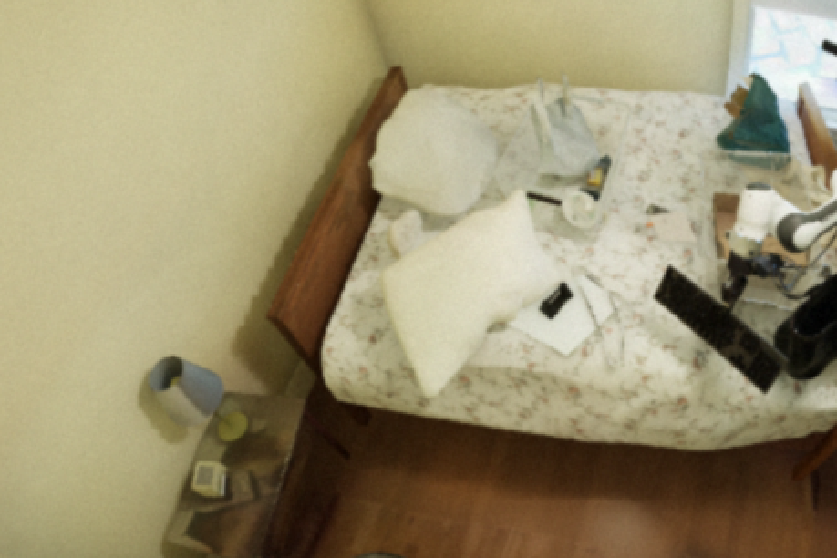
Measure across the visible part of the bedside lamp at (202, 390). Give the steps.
Actual span: about 20.7 cm
Edges: (188, 426), (211, 370)
Span in pixels = sqrt((211 - 188)^2 + (426 - 370)^2) = 61 px
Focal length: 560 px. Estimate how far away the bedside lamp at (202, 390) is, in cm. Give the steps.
Depth = focal length * actual span / span in pixels = 560 * 20.7 / 61 = 190.0 cm
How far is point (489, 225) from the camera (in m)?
1.753
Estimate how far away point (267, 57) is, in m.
2.049
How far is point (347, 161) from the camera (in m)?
2.247
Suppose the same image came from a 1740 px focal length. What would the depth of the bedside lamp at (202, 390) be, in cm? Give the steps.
Depth = focal length * actual span / span in pixels = 1740 * 20.7 / 61 = 590.5 cm
